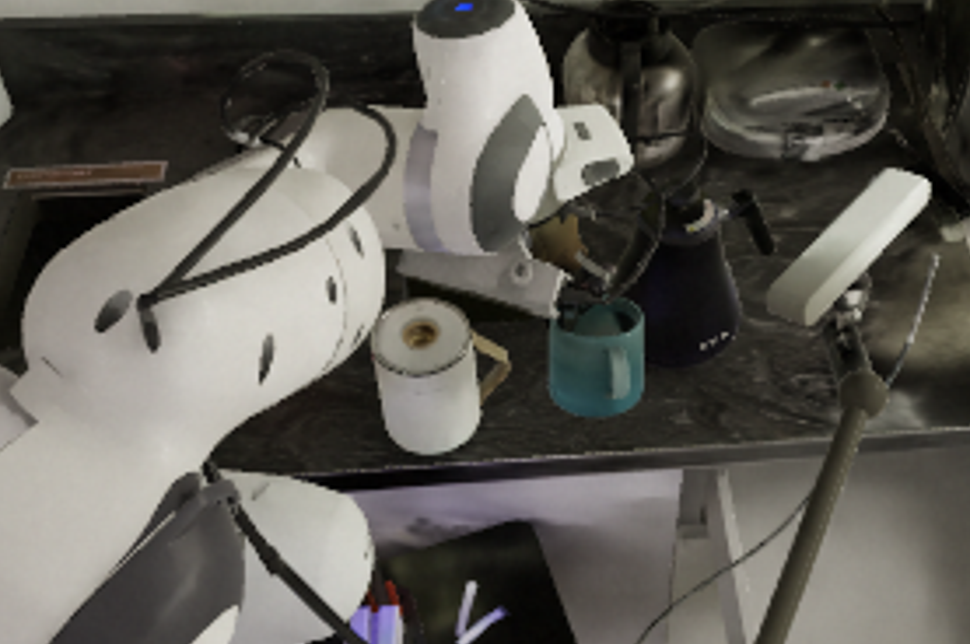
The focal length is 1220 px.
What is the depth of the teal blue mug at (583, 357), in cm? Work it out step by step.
Physical size ≈ 8.2 cm
Edge pixels: (549, 357), (644, 357)
Size in pixels = 644 − 549 = 95 px
Distance = focal length × physical size ÷ size in pixels = 1220 × 8.2 ÷ 95 = 105.3 cm
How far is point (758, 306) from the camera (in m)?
1.35
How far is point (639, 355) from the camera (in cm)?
106.2
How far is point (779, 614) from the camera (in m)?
0.83
